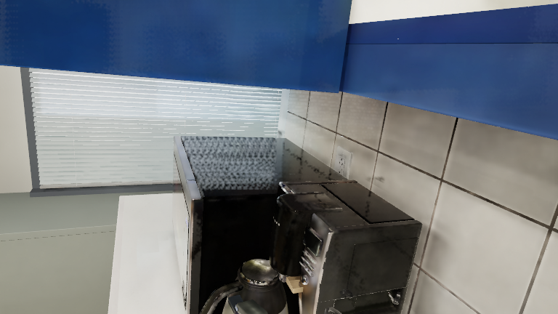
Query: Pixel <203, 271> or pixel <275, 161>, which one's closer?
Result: Pixel <203, 271> is in front.
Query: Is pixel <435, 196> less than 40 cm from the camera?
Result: No.
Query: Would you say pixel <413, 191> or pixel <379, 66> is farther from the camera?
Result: I'd go with pixel <413, 191>.
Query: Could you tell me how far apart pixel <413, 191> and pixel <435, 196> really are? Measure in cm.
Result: Best guess: 6.1 cm.
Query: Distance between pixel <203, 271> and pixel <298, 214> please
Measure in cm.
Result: It's about 27.3 cm.
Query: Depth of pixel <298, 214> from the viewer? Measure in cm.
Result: Estimated at 56.2 cm.
